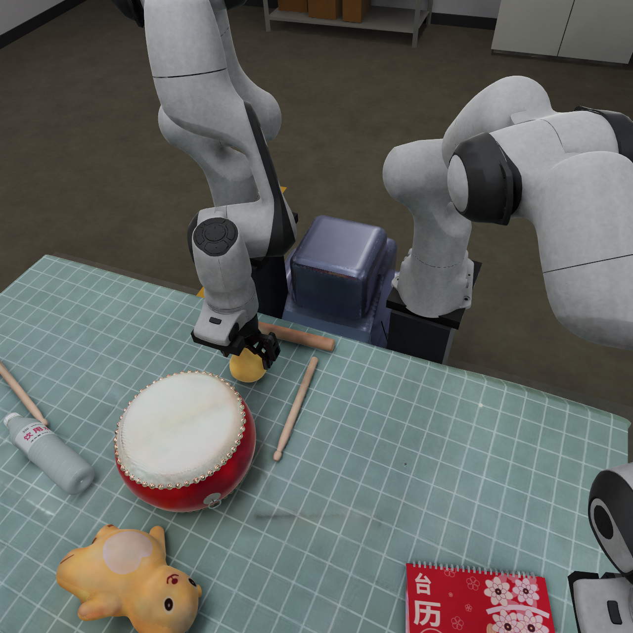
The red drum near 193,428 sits 845 millimeters from the camera.
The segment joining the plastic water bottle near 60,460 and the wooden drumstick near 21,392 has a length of 237 millimeters.
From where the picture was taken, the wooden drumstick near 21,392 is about 1050 millimeters away.
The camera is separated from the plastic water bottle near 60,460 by 901 millimeters.
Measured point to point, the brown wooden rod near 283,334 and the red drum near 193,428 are 329 millimeters apart.
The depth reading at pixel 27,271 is 1309 millimeters.
